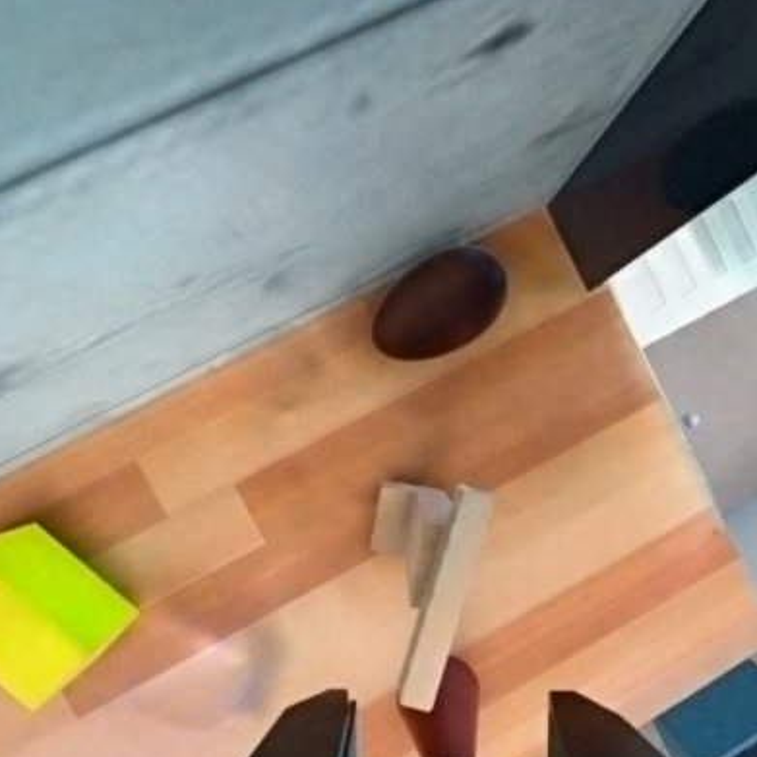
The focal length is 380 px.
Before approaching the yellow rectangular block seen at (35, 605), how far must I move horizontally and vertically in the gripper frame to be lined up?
145 mm left, 18 mm down
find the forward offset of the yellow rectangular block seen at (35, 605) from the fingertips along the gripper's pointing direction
71 mm
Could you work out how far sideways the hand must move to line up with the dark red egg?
5 mm left
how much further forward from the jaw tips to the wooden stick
44 mm
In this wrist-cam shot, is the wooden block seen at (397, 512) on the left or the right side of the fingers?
Left
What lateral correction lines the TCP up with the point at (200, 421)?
103 mm left
